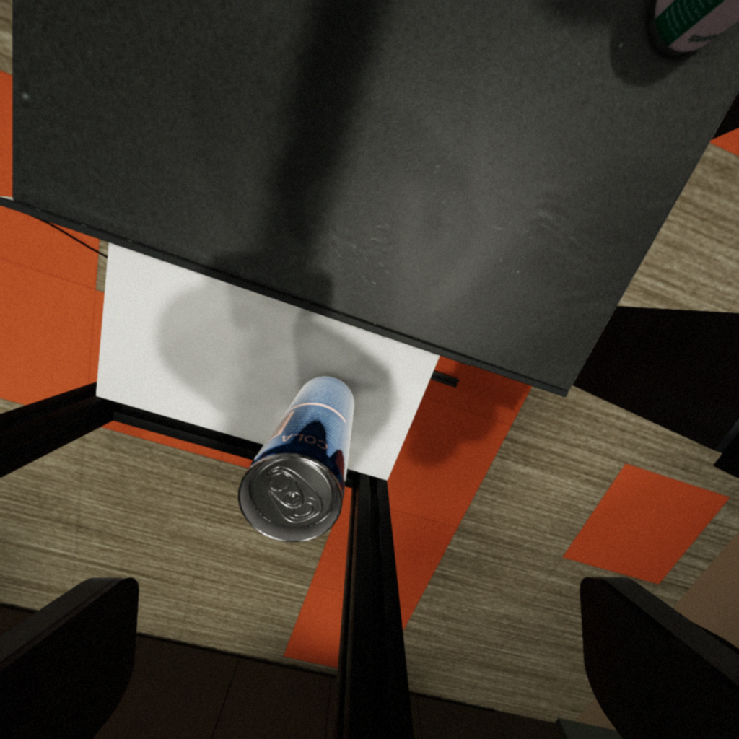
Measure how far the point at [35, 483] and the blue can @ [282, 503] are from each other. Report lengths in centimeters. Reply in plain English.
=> It's about 163.1 cm.
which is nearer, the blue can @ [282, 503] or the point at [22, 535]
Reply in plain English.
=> That's the blue can @ [282, 503].
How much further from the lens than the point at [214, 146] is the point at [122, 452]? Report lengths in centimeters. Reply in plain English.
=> Close to 85.6 cm.
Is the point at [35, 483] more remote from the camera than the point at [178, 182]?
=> yes
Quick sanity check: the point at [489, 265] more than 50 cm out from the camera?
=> no
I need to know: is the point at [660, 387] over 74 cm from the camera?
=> no
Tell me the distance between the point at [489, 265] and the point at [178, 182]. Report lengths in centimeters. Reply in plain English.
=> Best guess: 25.1 cm.
